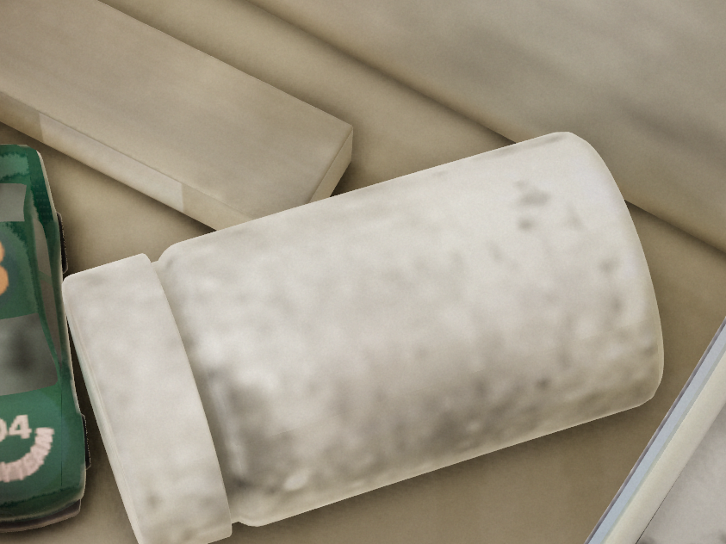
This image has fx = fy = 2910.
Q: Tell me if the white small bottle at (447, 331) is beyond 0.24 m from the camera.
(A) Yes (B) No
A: A
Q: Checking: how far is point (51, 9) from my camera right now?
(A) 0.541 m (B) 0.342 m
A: A
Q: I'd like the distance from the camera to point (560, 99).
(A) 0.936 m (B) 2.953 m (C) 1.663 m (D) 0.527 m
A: D
